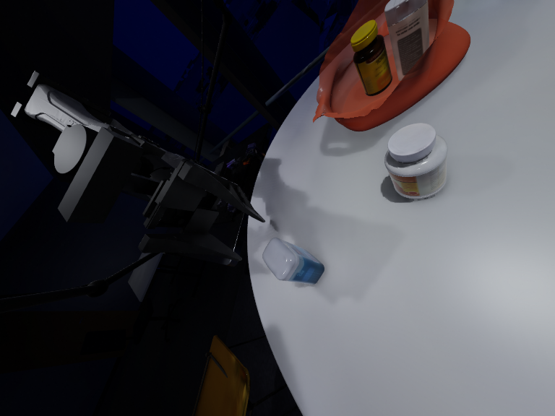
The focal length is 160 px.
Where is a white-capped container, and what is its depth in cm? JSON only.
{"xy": [277, 260], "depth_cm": 22.4}
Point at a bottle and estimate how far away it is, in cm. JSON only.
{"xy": [402, 176], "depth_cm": 18.7}
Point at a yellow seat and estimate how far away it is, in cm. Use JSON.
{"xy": [224, 388], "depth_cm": 73.0}
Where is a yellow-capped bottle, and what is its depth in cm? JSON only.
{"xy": [371, 58], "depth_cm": 28.3}
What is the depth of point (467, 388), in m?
0.146
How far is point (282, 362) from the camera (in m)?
0.261
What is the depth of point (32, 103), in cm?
28.7
